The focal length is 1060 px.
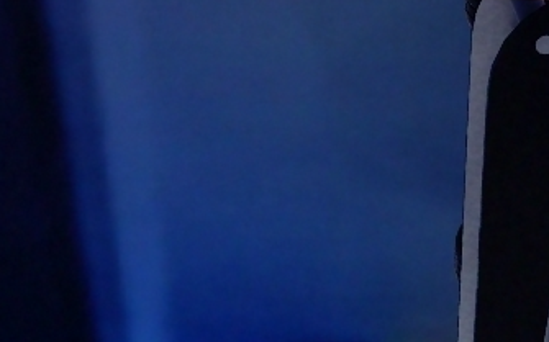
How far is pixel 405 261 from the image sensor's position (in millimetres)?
1177

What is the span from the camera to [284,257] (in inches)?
46.70

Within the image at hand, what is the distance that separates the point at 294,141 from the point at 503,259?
1.421ft

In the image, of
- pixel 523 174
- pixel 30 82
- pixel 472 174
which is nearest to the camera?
pixel 523 174

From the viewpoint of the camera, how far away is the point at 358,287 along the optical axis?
3.929 ft

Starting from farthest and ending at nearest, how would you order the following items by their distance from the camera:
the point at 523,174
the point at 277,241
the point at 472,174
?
1. the point at 277,241
2. the point at 472,174
3. the point at 523,174

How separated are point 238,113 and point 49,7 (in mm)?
222

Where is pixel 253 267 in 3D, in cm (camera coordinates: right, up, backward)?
(-2.4, -10.9, -119.5)

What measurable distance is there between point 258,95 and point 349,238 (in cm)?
19.6

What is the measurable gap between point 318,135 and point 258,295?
0.217 meters

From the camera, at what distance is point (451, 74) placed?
1068 mm

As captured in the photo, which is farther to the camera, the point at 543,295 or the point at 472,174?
the point at 472,174

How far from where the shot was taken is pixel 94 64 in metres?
1.091

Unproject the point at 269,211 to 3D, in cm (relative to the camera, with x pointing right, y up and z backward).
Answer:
(-0.5, -4.5, -115.9)

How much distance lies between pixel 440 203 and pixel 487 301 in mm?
413

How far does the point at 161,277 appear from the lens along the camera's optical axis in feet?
3.972

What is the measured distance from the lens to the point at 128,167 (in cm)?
114.6

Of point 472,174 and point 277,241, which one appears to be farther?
point 277,241

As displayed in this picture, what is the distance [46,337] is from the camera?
1264 mm

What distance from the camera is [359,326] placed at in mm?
1223

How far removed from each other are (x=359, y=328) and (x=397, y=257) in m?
0.105

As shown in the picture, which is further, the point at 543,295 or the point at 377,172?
the point at 377,172

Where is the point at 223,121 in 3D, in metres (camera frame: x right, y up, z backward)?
(-0.053, 0.052, -1.111)
